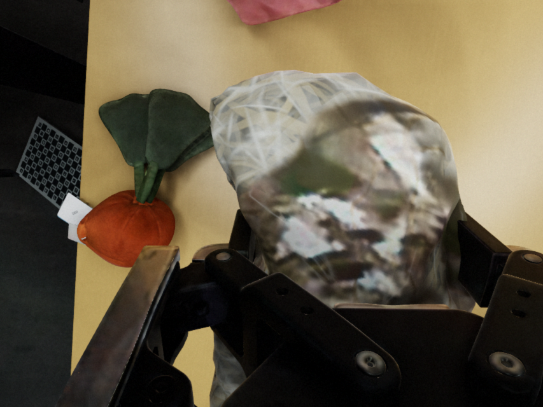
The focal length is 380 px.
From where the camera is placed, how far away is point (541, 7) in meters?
0.395

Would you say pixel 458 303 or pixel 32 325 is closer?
pixel 458 303

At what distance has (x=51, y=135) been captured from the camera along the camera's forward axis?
1089mm

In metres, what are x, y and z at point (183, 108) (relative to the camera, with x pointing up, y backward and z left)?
(0.097, -0.381, 0.090)

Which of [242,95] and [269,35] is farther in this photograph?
[269,35]

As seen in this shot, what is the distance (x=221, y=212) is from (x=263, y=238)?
288 millimetres

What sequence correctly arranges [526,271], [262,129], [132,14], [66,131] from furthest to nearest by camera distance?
[66,131] → [132,14] → [262,129] → [526,271]

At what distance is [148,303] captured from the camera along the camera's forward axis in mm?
90

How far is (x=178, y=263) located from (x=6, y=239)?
1337 millimetres

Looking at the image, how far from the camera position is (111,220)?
13.60 inches

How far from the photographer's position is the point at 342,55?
39.7 cm

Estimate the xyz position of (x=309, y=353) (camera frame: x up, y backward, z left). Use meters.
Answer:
(-0.031, -0.079, -0.008)

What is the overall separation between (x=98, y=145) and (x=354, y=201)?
353 mm

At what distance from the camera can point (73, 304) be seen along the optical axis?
3.961 feet

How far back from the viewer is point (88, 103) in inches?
15.68

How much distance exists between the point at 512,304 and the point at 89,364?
0.093 meters

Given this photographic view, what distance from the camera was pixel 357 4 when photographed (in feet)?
1.280
